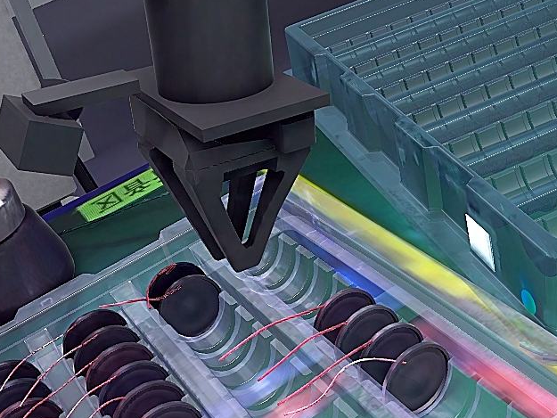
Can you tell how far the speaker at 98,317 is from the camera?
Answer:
~49.6 centimetres
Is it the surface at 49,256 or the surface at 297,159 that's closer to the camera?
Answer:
the surface at 297,159
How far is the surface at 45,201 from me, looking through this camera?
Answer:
~95.3 centimetres
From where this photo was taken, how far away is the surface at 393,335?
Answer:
~42.1 centimetres
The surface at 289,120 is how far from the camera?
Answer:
~39.9 centimetres
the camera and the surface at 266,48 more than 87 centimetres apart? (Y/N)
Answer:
N
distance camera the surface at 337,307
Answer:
~45.1 centimetres
